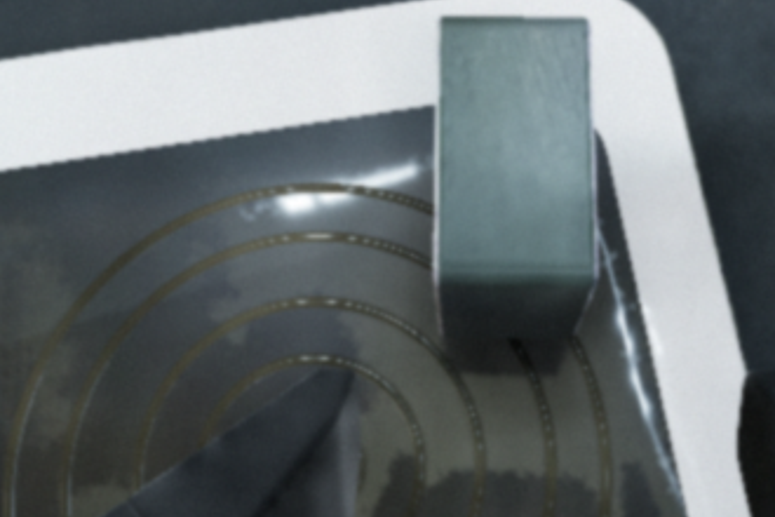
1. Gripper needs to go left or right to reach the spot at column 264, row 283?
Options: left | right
left
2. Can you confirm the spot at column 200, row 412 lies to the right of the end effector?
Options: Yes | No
No
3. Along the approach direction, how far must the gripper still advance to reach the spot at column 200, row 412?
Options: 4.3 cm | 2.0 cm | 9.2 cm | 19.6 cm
4.3 cm
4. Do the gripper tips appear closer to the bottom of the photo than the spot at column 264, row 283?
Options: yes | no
yes
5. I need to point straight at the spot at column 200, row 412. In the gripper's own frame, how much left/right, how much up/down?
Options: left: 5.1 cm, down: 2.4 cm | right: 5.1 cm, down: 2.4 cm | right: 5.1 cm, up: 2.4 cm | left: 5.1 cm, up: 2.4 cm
left: 5.1 cm, down: 2.4 cm
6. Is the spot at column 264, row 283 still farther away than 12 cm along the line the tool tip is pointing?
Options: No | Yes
No
